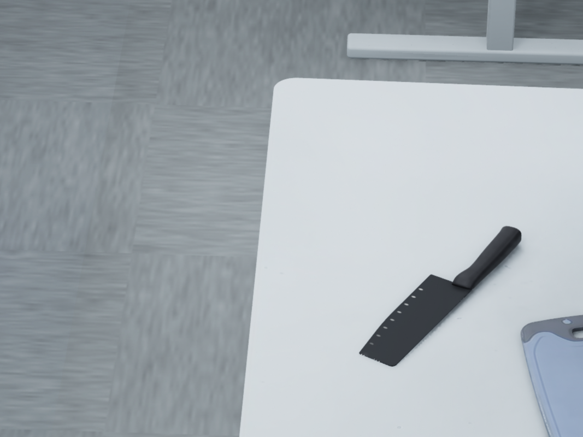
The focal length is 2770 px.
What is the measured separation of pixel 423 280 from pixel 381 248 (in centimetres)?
8.3

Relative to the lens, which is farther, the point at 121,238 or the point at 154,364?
the point at 121,238

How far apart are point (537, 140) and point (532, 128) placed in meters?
0.030

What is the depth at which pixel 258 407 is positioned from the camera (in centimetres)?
302.8

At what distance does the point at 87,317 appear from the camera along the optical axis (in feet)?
14.857

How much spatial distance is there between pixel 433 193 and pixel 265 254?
249mm

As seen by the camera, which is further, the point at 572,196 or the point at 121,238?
the point at 121,238

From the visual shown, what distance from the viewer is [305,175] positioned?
3435mm

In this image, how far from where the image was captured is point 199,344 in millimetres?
4467

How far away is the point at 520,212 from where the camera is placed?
336.8 cm

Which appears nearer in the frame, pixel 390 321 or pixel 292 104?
pixel 390 321

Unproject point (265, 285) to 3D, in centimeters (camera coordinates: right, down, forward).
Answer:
(-3.1, 7.9, 322.8)

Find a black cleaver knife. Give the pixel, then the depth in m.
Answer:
[439,295], 3.203 m

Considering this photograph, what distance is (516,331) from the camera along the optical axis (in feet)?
10.353

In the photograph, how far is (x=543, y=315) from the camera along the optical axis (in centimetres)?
318.3

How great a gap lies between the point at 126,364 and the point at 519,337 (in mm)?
1381

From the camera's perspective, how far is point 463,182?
134.85 inches

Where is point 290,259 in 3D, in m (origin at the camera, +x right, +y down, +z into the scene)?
(-0.001, 0.049, 3.275)
